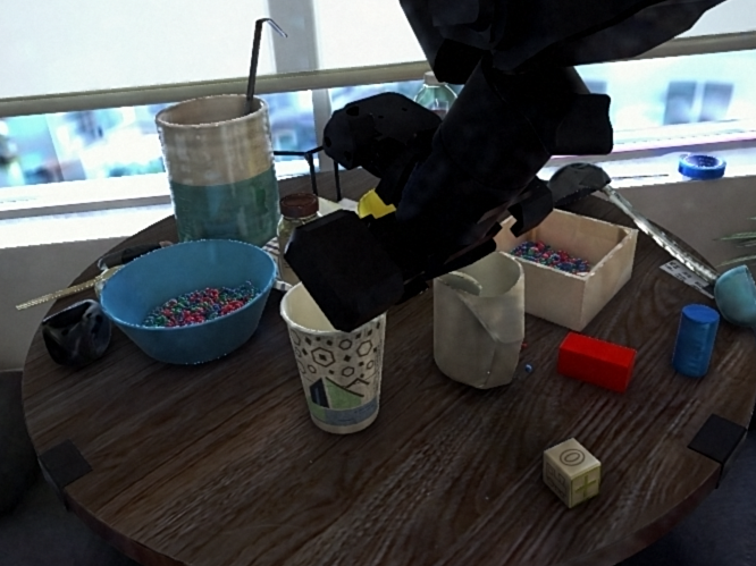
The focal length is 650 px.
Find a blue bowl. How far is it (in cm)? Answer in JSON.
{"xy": [210, 315], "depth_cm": 68.5}
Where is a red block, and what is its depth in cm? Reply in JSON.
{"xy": [579, 352], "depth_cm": 58.3}
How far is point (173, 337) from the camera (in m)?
0.60
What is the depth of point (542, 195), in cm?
43.0
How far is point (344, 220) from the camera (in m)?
0.36
